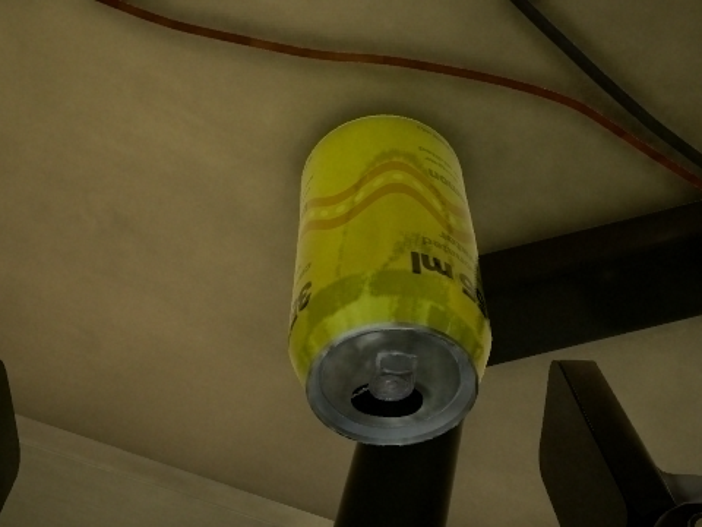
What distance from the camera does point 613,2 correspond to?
0.323m

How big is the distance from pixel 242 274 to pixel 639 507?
1.010 feet

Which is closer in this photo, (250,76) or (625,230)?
(250,76)

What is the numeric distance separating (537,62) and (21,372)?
0.965 feet

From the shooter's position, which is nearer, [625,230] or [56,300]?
[625,230]

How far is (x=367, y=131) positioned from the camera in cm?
33.1

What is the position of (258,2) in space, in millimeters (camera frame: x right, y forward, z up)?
(-34, 320, 97)

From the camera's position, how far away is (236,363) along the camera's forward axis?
0.436 metres

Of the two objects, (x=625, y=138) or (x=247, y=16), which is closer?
(x=247, y=16)

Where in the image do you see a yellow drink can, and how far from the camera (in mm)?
(364, 193), 297 mm

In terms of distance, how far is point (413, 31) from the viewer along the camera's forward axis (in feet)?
1.077

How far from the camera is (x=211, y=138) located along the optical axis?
0.356 metres

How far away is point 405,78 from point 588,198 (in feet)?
0.323

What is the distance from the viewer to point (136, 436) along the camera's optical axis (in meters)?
0.471

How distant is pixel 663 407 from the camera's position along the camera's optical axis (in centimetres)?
45.8

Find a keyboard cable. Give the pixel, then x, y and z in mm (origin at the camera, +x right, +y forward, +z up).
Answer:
(525, 9), at (62, 314, 91)

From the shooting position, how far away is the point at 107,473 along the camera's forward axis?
46.5 centimetres

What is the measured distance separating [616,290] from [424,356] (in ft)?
0.466

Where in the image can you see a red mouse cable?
[682, 173]

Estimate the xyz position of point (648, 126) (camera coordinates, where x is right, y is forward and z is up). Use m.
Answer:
(0.111, 0.330, 0.051)
